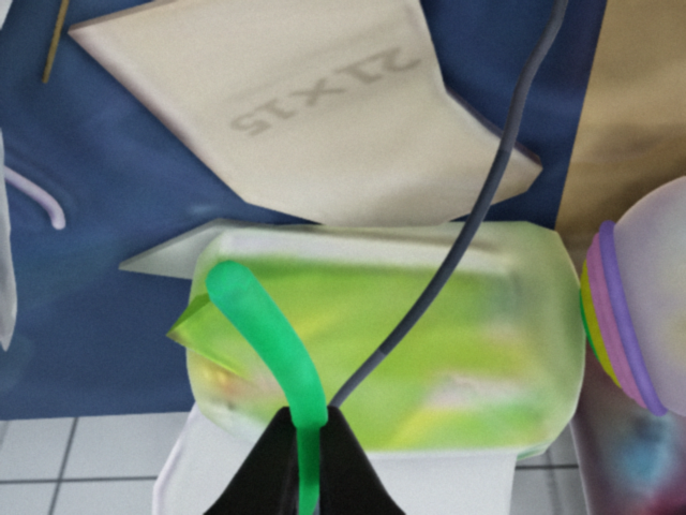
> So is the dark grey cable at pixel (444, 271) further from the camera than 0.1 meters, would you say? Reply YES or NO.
YES.
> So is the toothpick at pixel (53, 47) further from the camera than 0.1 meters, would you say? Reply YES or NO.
YES.
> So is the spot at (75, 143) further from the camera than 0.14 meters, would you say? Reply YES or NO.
YES.
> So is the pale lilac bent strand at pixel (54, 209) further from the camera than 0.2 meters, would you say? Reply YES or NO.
YES.
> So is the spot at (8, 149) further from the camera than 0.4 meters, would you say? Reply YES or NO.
NO.
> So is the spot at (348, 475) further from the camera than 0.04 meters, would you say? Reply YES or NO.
YES.
